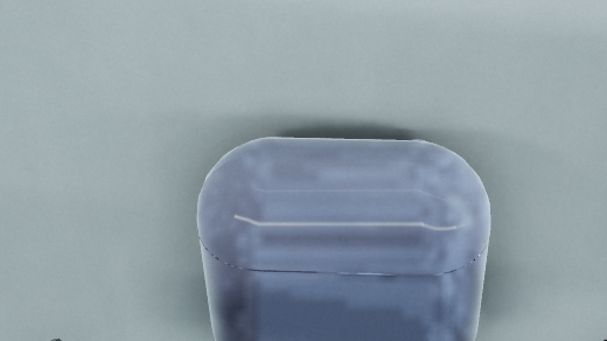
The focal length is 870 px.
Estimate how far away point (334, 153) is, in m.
0.129
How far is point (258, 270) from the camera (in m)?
0.129
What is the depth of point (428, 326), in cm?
13.4
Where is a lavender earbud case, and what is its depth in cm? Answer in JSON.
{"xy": [358, 285], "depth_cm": 13.0}
